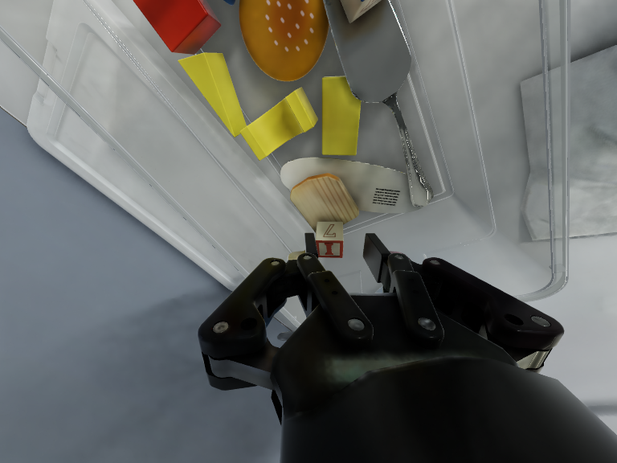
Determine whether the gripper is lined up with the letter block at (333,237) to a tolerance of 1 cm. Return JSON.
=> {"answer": false}
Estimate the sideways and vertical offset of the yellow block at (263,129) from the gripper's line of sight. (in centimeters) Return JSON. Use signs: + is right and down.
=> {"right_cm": -6.1, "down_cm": -8.5}
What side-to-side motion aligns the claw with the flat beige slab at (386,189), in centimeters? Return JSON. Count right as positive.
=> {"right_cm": 5.9}
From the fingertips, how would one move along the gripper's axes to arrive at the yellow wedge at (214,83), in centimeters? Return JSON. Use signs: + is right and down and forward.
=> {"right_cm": -9.6, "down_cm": -11.8, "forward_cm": 4.9}
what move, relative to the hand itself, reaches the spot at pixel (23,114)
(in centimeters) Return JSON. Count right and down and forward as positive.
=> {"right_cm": -35.0, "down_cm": -10.4, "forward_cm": 14.7}
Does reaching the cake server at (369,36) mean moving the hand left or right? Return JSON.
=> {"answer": "right"}
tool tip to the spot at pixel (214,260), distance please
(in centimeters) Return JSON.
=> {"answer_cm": 24.1}
